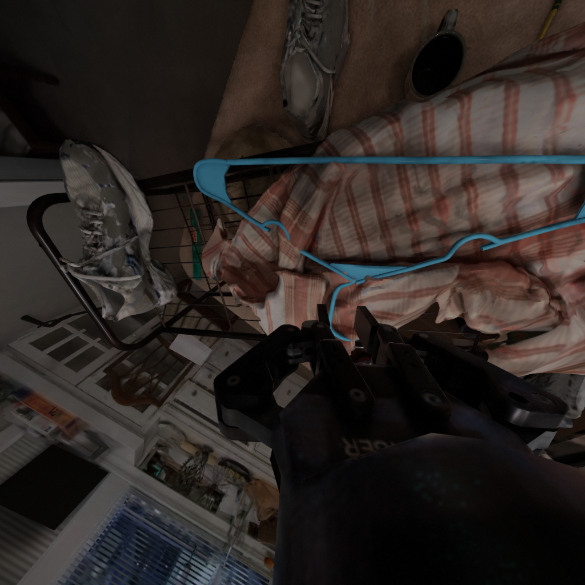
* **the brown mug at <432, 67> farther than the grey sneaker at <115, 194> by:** 9 cm
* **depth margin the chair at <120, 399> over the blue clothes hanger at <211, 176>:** 103 cm
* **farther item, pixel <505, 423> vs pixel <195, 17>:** pixel <195, 17>
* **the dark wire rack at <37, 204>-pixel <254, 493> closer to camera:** the dark wire rack at <37, 204>
